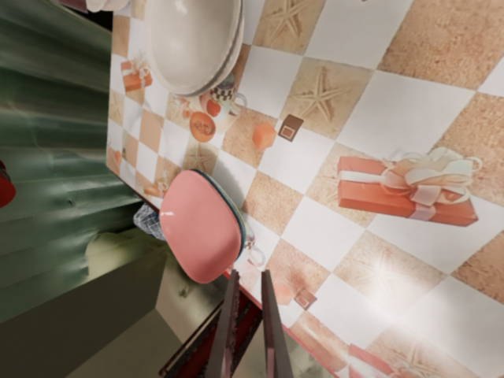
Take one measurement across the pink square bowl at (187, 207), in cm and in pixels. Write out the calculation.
Real size ~ 14.6 cm
Edges: (170, 185), (226, 269)
Size in the image = sqrt((226 - 170)**2 + (269 - 185)**2) = 101 px
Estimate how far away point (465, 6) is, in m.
0.114
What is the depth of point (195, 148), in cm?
26.4
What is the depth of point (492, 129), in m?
0.117
